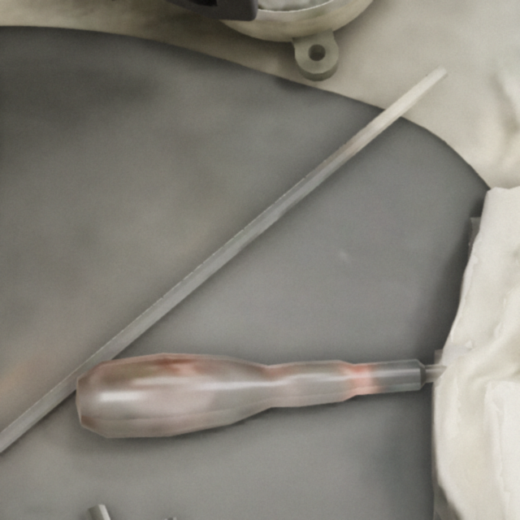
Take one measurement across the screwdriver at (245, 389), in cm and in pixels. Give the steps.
True size ≈ 10.1 cm
Endpoints: (75, 399), (436, 379)
Size in pixels = sqrt((436 - 75)^2 + (399 - 379)^2) = 362 px
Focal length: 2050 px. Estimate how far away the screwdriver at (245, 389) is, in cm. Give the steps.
Depth = focal length * true size / size in pixels = 2050 * 10.1 / 362 = 57.2 cm
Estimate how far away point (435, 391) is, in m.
0.568
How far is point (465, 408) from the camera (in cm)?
54.6
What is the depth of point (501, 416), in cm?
53.2
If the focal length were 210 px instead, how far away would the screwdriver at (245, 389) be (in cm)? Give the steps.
Depth = focal length * true size / size in pixels = 210 * 10.1 / 362 = 5.9 cm
